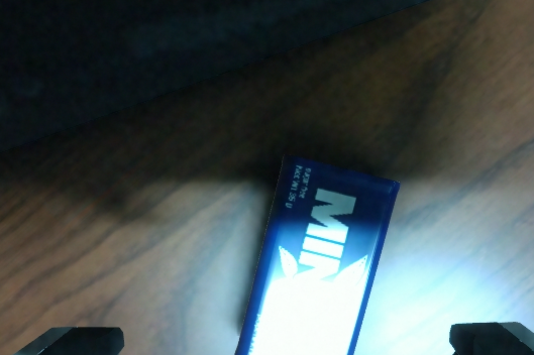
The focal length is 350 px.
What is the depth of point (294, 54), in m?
0.13
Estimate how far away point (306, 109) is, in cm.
13.2
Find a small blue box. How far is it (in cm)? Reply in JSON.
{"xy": [345, 231], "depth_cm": 11.3}
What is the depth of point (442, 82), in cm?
13.2
